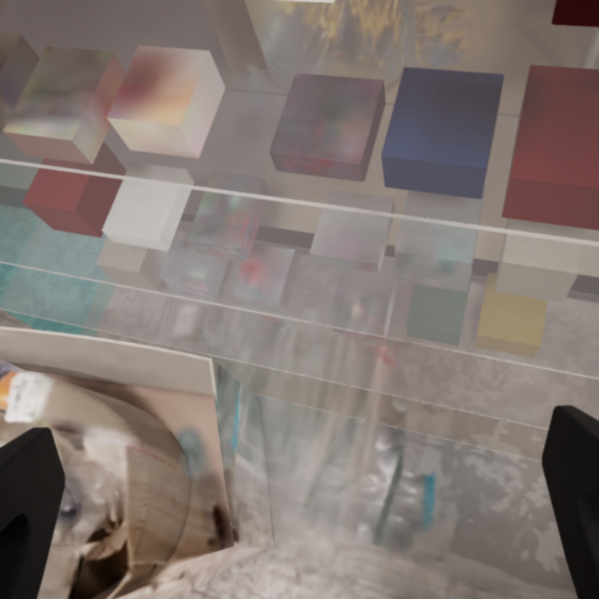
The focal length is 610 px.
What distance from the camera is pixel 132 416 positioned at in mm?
1106

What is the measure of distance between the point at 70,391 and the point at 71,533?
0.775ft

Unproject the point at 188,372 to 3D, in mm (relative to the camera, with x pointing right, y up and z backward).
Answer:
(-189, -124, -1039)

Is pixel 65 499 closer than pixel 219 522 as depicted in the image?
Yes

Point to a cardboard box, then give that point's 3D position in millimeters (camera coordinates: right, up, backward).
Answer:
[232, 435], at (-108, -218, -978)

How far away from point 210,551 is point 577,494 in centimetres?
109.7

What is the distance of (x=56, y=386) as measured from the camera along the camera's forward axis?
1.082 metres

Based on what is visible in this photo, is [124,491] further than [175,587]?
Yes

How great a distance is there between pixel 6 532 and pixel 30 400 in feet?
3.475

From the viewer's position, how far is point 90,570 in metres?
0.967

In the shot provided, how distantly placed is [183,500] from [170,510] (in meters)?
0.041

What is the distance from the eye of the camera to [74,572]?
0.964 meters

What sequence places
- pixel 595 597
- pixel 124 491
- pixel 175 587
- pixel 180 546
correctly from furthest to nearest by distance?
pixel 180 546, pixel 124 491, pixel 175 587, pixel 595 597

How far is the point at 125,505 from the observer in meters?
1.012

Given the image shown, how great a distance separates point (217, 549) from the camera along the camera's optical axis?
1090 mm

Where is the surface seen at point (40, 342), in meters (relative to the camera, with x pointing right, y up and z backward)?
(-0.433, -0.071, -1.020)

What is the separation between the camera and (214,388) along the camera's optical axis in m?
0.929

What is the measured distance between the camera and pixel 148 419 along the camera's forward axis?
1.164 m
